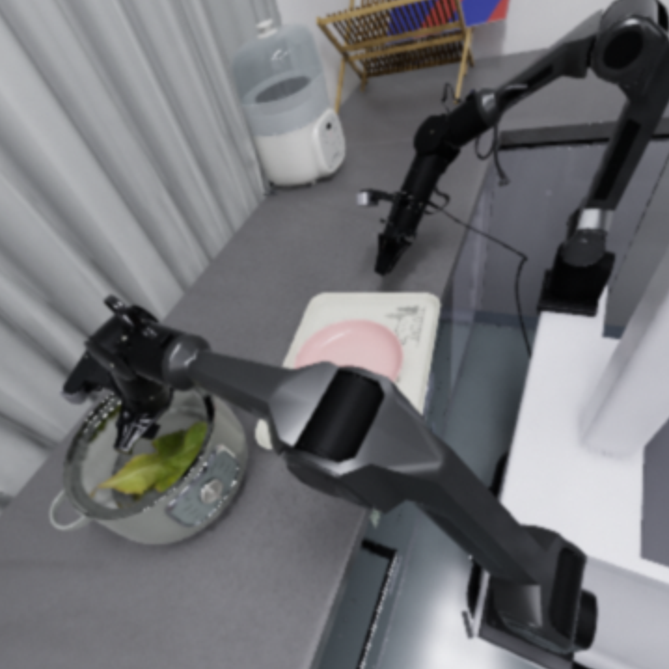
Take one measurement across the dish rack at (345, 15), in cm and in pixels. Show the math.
Real span ≈ 45.4 cm
Opposite edges: (335, 47), (473, 30)
Span in the image = sqrt((473 - 335)^2 + (47 - 30)^2) = 139 px
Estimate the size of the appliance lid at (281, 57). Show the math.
Real span ≈ 22.3 cm
Opposite edges: (233, 73), (316, 46)
Span in the image = sqrt((316 - 233)^2 + (73 - 46)^2) = 87 px
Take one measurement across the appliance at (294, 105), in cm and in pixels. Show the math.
Real span ≈ 23.7 cm
Opposite edges: (248, 124), (327, 92)
Span in the image = sqrt((327 - 248)^2 + (124 - 92)^2) = 85 px
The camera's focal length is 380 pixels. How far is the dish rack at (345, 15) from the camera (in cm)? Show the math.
Distance = focal length * real span / span in the image = 380 * 45.4 / 139 = 124.1 cm
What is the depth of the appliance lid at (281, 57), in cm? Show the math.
Distance = focal length * real span / span in the image = 380 * 22.3 / 87 = 97.4 cm
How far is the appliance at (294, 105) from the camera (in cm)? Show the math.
Distance = focal length * real span / span in the image = 380 * 23.7 / 85 = 106.0 cm
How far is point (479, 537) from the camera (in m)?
0.31
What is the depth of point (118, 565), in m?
0.60
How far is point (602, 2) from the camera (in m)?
1.21
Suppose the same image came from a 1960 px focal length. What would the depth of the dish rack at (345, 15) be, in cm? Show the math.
Distance = focal length * real span / span in the image = 1960 * 45.4 / 139 = 640.2 cm
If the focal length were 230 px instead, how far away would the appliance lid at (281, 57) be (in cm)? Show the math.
Distance = focal length * real span / span in the image = 230 * 22.3 / 87 = 59.0 cm
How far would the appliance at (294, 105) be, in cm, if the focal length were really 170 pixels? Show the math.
Distance = focal length * real span / span in the image = 170 * 23.7 / 85 = 47.4 cm
